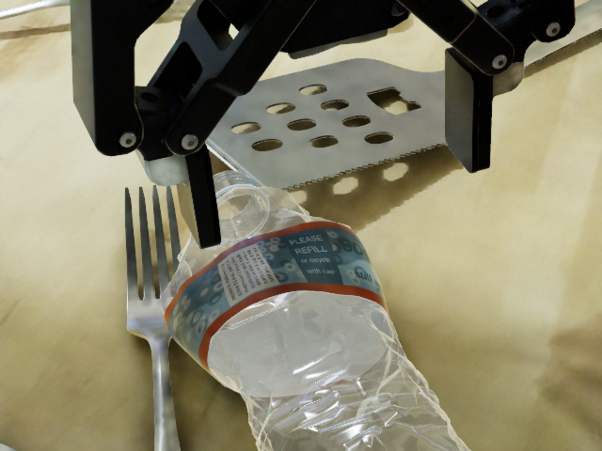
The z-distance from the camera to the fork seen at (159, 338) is 568 mm.
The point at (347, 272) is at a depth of 552 mm.
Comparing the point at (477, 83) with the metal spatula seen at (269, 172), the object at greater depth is the metal spatula seen at (269, 172).
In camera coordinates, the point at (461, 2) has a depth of 429 mm.
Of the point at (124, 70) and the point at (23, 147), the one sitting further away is the point at (23, 147).
